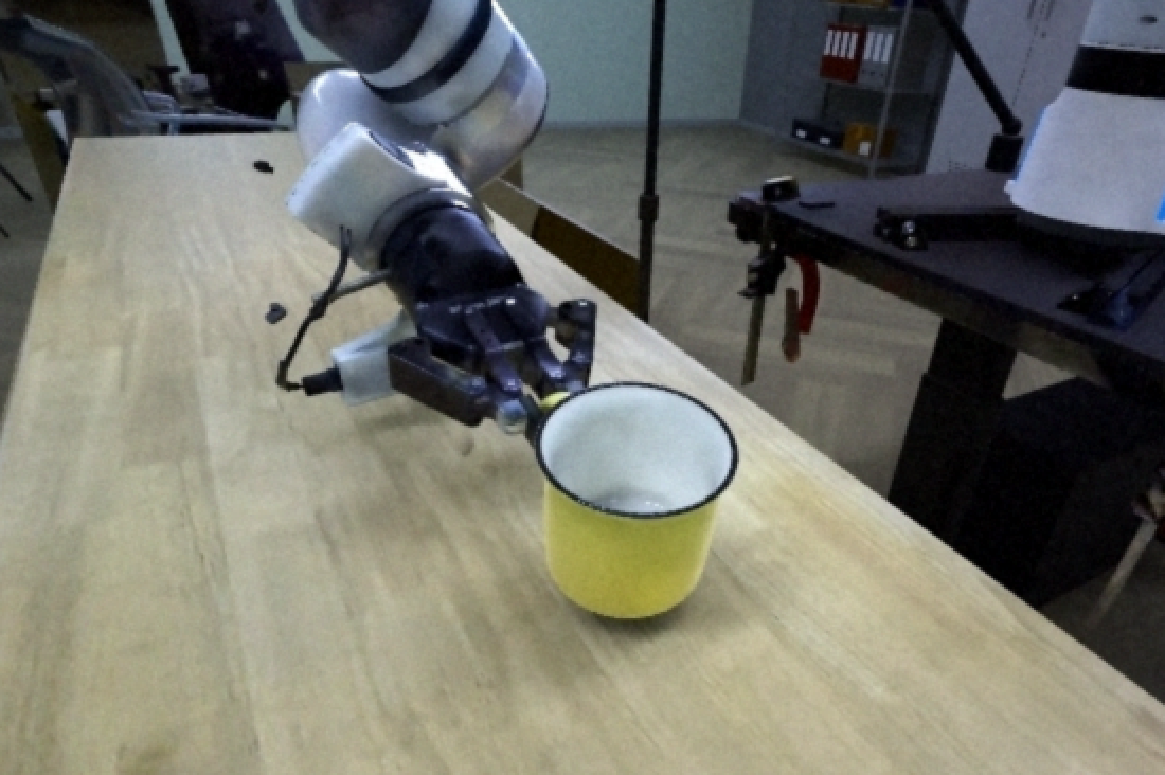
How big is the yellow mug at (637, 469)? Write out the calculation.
Actual span ≈ 11.9 cm
Edges: (628, 381), (654, 613)
Span in pixels = √((654 − 628)² + (613 − 381)²) = 233 px
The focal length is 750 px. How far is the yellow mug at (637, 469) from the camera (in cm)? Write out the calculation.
Depth = focal length × actual span / span in pixels = 750 × 11.9 / 233 = 38.3 cm
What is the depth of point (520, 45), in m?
0.495
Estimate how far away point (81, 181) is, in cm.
104.5
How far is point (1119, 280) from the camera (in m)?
0.611
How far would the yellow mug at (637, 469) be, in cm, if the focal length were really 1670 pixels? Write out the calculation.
Depth = focal length × actual span / span in pixels = 1670 × 11.9 / 233 = 85.3 cm
